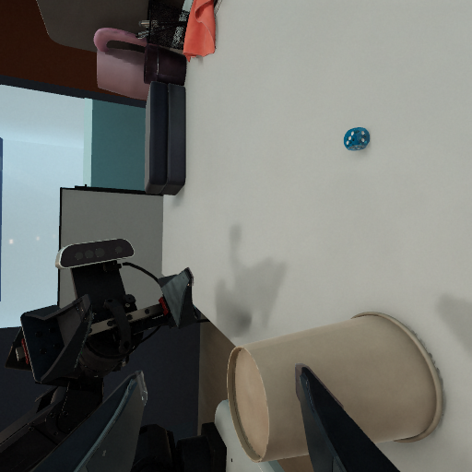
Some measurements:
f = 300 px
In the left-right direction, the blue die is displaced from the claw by 8.7cm to the right.
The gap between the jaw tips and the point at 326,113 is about 22.2cm.
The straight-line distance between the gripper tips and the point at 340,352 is 8.0cm.
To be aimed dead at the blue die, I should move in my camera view up.
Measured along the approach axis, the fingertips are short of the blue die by 13.3cm.
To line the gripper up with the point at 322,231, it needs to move 7.6cm to the right.
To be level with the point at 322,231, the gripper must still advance 15.6cm.
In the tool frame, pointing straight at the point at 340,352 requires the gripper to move down.
